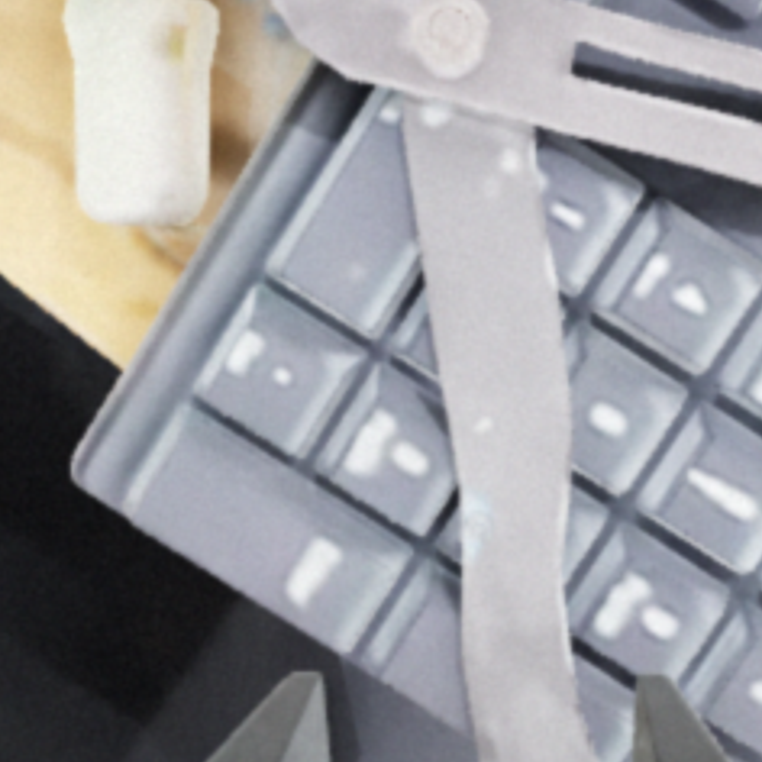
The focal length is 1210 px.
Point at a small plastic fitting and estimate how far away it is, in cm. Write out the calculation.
Location: (163, 175)
Edges: (74, 106), (209, 106)
Span in pixels = 209 - 74 = 135 px
True span ≈ 1.7 cm
Depth = focal length × true span / span in pixels = 1210 × 1.7 / 135 = 15.2 cm
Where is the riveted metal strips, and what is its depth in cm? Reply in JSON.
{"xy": [521, 447], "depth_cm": 15.2}
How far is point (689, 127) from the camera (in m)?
0.146
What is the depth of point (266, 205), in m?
0.159
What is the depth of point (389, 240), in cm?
15.2
